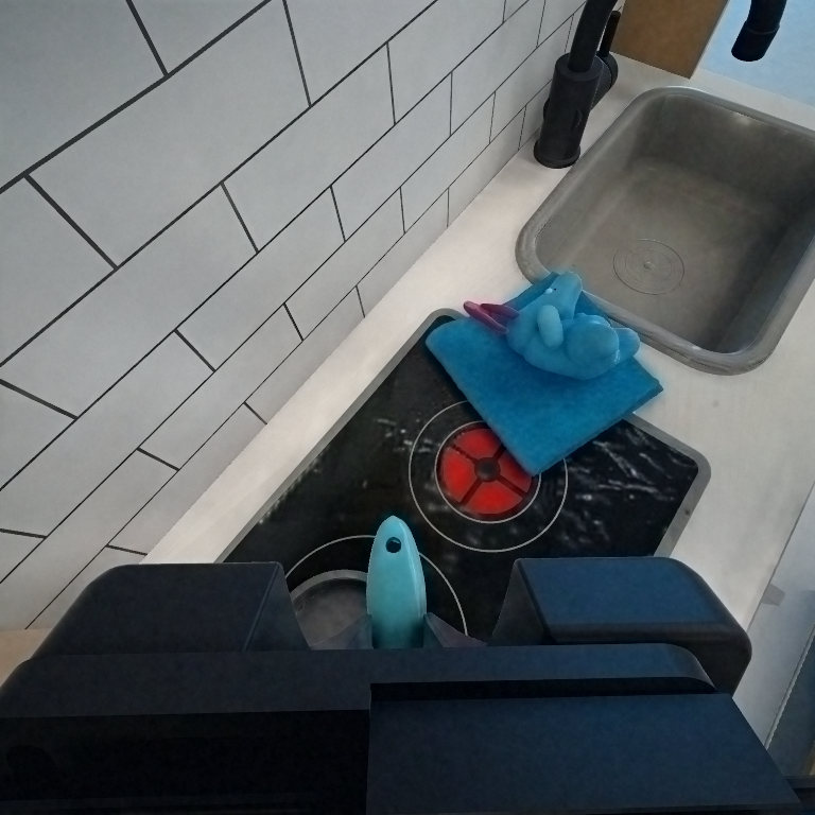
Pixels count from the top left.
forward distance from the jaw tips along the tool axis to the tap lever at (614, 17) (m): 0.283
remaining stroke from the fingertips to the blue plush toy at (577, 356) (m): 0.124
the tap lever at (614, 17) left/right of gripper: right
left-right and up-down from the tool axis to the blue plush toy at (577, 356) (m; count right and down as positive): +0.098, -0.050
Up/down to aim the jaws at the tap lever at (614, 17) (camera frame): up
